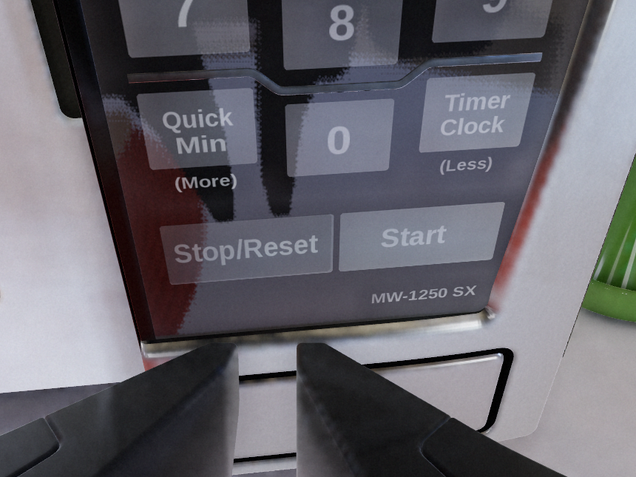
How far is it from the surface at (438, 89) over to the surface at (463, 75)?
0.4cm
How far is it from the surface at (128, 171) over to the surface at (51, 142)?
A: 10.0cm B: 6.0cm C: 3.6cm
C
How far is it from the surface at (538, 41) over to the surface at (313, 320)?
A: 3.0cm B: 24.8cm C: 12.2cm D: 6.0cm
D
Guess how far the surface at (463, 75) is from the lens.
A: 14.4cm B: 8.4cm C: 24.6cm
B
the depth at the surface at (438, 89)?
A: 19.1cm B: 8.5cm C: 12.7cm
B
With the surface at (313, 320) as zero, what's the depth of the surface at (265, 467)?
2.0cm
